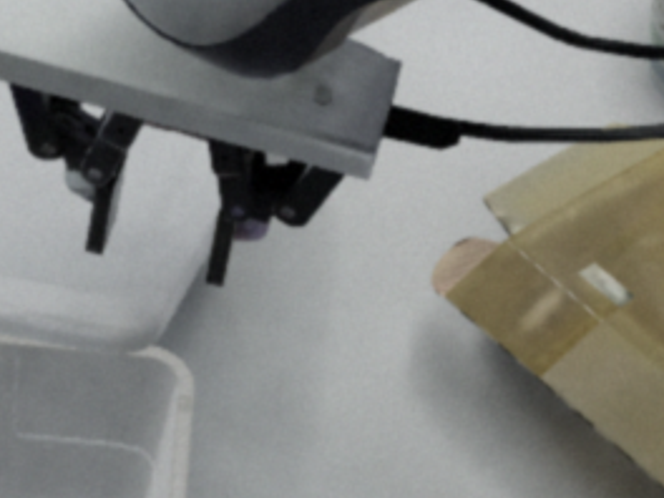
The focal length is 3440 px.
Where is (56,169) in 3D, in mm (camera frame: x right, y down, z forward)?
(-113, -33, 1418)

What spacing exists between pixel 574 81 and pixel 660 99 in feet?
0.13

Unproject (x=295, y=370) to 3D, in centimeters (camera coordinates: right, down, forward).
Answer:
(-1.5, 5.2, 146.9)

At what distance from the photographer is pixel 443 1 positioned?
5.286 feet

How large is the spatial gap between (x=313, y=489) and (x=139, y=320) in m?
0.15

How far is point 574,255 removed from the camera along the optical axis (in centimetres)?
143.7

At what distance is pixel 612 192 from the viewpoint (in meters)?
1.47

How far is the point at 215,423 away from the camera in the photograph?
1448 mm

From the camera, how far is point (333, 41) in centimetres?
100.0

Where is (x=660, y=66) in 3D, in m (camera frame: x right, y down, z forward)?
(0.150, -0.084, 1.571)

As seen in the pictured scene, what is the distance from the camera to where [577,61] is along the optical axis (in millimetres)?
1595

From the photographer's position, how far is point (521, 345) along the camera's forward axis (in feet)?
4.63

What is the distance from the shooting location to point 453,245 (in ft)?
4.80

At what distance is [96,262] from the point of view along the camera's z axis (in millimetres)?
1361
